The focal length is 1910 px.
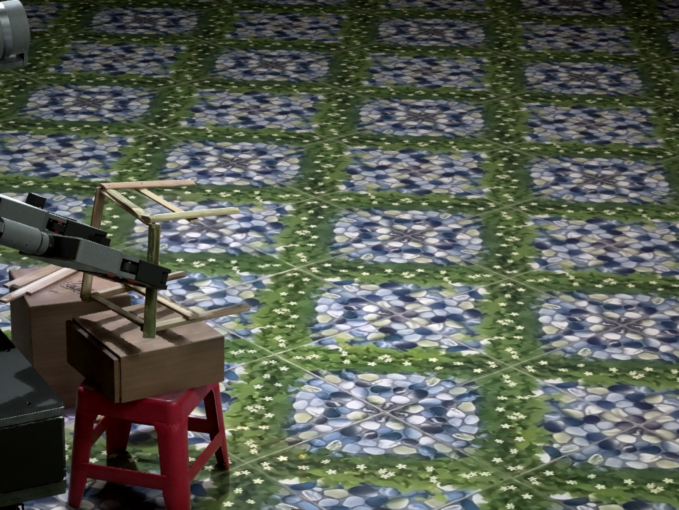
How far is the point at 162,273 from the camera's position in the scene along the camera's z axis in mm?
3653

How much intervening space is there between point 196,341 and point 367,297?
123.3cm

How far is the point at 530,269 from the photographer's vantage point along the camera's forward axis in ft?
17.122

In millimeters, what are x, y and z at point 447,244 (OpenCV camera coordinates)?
(306, -29, 5384)

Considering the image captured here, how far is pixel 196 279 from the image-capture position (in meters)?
5.098

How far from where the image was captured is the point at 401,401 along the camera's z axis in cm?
443.1

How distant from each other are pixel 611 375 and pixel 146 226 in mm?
1536

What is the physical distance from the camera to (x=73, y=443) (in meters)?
3.894

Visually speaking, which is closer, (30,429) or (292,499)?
(30,429)

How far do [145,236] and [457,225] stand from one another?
2.963 feet

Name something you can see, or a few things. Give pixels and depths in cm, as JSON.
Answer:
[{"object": "red plastic stool", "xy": [176, 453], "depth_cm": 383.1}, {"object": "broad pale stick", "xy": [8, 299], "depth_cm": 428.4}, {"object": "tan stick", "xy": [65, 276], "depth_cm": 441.8}]

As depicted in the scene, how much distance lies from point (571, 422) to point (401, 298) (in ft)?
2.635

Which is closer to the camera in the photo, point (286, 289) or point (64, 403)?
point (64, 403)

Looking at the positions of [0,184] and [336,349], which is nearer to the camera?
[336,349]

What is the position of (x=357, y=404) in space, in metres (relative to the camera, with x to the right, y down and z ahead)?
(0.042, 0.344, 4.412)

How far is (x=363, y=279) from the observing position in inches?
201.75

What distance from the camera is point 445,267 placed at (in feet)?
17.121

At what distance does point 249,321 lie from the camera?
190.88 inches
